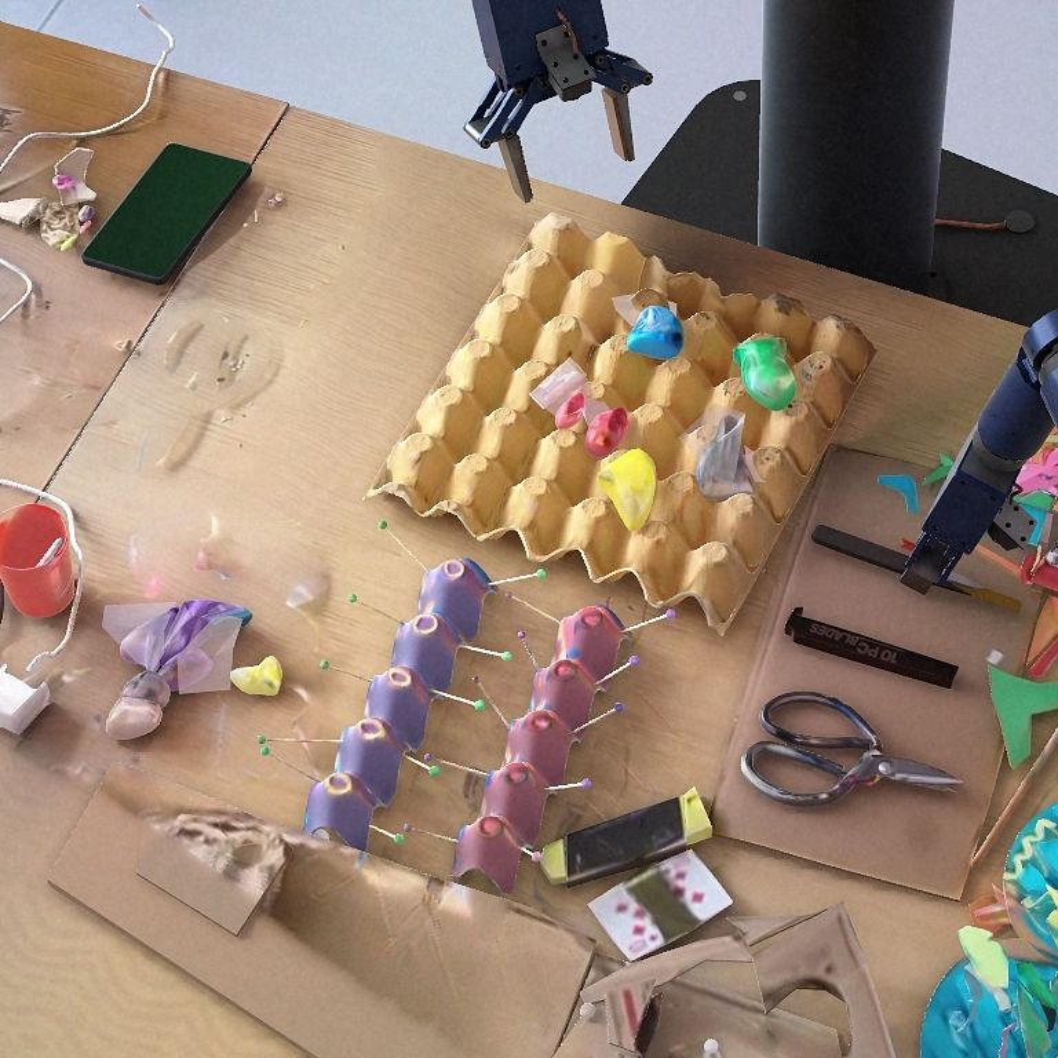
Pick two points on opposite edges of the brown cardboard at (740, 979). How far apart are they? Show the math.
Actual size ≈ 20.2 cm
Edges: (586, 979), (871, 979)
Size in the image = 871 − 586 = 285 px
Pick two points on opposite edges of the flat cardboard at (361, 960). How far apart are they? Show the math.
Actual size ≈ 38.3 cm
Edges: (60, 854), (563, 1032)
Size in the image = √((563 − 60)² + (1032 − 854)²) = 534 px
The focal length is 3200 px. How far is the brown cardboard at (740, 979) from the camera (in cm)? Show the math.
Depth = focal length × actual size ÷ size in the image = 3200 × 20.2 ÷ 285 = 226.8 cm
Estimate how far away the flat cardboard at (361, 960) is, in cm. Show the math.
Depth = focal length × actual size ÷ size in the image = 3200 × 38.3 ÷ 534 = 229.5 cm
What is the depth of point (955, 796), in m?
2.296
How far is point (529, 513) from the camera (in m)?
2.409
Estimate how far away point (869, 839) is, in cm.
227.4
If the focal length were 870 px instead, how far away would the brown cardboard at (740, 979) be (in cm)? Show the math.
Depth = focal length × actual size ÷ size in the image = 870 × 20.2 ÷ 285 = 61.7 cm
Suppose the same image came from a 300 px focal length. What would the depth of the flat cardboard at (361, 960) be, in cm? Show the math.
Depth = focal length × actual size ÷ size in the image = 300 × 38.3 ÷ 534 = 21.5 cm
